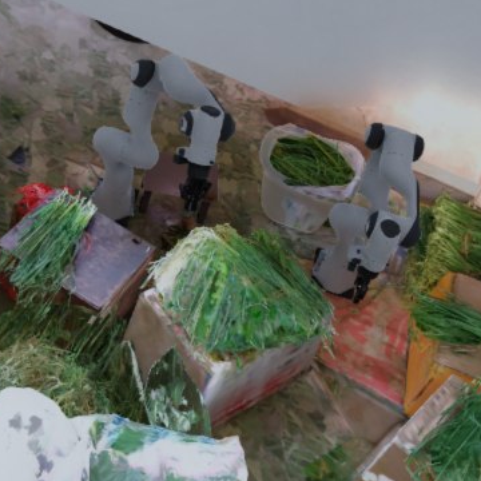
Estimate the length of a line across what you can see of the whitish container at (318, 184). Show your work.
True size ≈ 38.0 cm
Opposite edges: (261, 165), (354, 197)
Size in pixels = √((354 - 261)² + (197 - 165)²) = 98 px
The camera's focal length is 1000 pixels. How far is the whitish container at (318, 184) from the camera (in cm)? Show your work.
Depth = focal length × true size / size in pixels = 1000 × 38.0 / 98 = 387.8 cm
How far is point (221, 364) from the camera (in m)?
3.142
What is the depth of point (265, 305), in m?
3.174
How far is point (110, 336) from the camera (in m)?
3.436
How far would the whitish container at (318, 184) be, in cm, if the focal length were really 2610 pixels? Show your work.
Depth = focal length × true size / size in pixels = 2610 × 38.0 / 98 = 1012.0 cm
